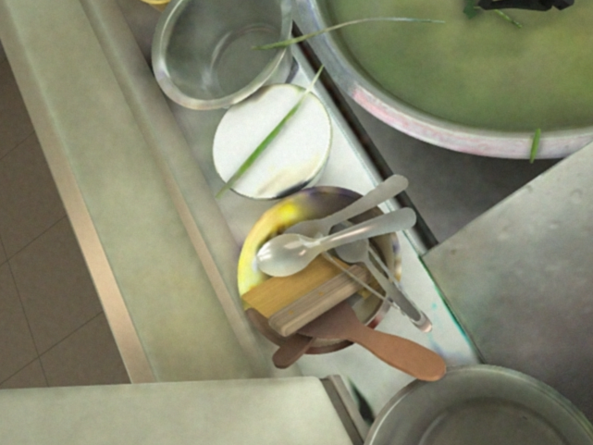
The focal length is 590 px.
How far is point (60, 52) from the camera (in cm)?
62.2
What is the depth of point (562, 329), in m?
0.55
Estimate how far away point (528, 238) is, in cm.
57.8
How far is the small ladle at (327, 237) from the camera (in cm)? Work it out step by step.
True size ≈ 17.2 cm
Edge pixels: (258, 265), (406, 207)
Apparent size = √((406 - 258)² + (265 - 207)²) = 159 px
Depth = focal length · true size / apparent size = 590 · 17.2 / 159 = 63.8 cm
